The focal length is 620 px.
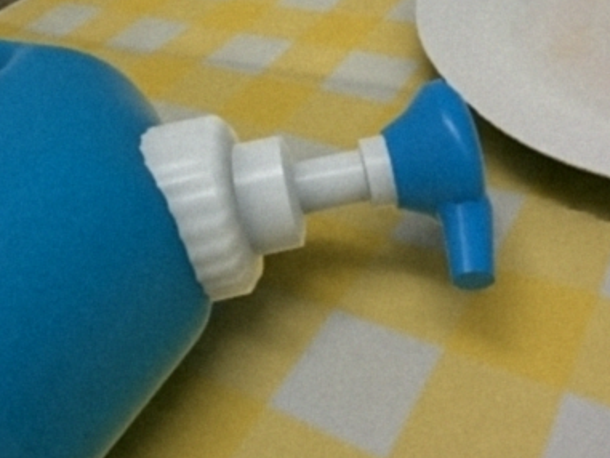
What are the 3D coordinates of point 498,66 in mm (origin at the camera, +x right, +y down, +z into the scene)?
(64, -54, 192)

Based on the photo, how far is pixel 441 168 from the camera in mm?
120

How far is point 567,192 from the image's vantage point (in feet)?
0.537

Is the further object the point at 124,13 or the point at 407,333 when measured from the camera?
the point at 124,13

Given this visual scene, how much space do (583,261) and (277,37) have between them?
160 mm

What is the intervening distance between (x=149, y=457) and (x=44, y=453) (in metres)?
0.036

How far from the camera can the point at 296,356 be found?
148 mm

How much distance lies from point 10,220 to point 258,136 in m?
0.112

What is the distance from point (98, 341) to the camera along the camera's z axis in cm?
10.9

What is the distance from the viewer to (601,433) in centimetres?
12.1

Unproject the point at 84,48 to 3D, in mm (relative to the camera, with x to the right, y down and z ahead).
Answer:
(-98, -82, 279)

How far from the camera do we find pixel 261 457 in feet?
0.439

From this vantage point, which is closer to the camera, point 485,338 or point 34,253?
point 34,253

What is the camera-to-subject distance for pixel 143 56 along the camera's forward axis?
261 millimetres

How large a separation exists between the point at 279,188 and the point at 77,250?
3.8 centimetres

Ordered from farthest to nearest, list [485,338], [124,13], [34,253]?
[124,13] > [485,338] > [34,253]

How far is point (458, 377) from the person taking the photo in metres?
0.136
